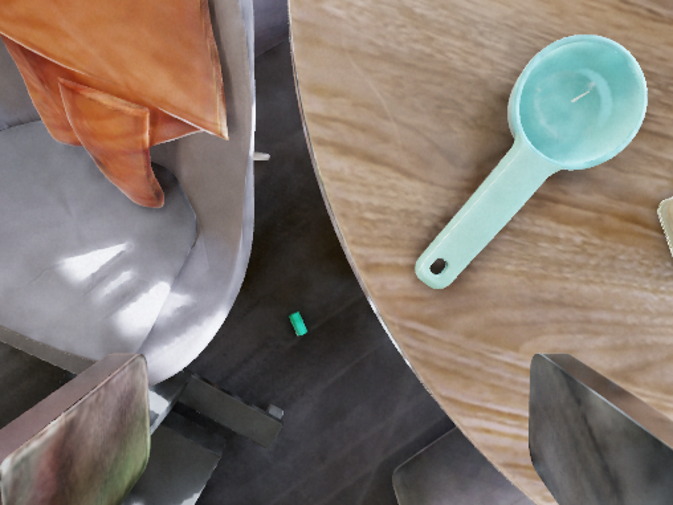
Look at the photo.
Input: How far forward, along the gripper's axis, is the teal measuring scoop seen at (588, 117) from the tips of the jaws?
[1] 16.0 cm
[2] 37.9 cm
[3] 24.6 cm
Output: [1]
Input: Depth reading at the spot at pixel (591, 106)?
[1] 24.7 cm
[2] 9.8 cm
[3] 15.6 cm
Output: [1]
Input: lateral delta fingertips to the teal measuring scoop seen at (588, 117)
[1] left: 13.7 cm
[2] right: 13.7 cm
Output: [2]
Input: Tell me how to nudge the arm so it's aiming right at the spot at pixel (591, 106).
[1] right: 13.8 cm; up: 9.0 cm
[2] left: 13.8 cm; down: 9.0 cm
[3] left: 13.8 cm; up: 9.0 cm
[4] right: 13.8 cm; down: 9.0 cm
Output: [1]
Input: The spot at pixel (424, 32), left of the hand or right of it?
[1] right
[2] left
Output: [1]
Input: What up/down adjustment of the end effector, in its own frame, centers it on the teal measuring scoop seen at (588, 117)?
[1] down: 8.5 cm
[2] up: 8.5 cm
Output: [2]
